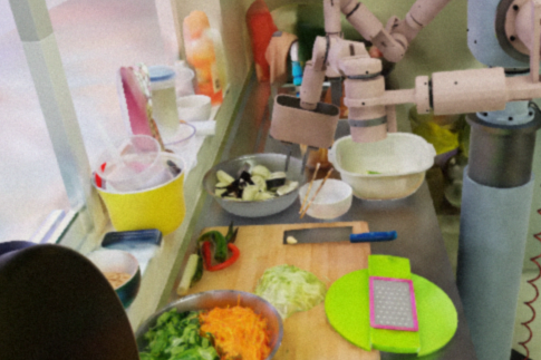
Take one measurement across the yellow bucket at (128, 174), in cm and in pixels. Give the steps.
True span ≈ 16.6 cm
Edges: (94, 166), (186, 165)
Span in pixels = √((186 - 94)² + (166 - 165)²) = 92 px
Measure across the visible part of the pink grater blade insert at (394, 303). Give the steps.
True span ≈ 9.0 cm
Edges: (369, 304), (415, 303)
Span in pixels = √((415 - 369)² + (304 - 303)²) = 46 px
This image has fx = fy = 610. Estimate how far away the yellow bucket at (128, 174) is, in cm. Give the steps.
Distance from the camera = focal length · true span / span in pixels = 610 · 16.6 / 92 = 110.1 cm
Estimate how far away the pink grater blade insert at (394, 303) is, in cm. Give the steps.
Distance from the camera = focal length · true span / span in pixels = 610 · 9.0 / 46 = 119.3 cm
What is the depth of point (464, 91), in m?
1.010
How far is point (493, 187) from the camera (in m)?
1.468
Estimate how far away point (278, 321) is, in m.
1.022
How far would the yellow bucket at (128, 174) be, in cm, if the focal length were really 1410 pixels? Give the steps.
Distance from the camera = focal length · true span / span in pixels = 1410 · 16.6 / 92 = 254.4 cm
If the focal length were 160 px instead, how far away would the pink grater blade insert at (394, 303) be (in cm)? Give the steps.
Distance from the camera = focal length · true span / span in pixels = 160 · 9.0 / 46 = 31.3 cm
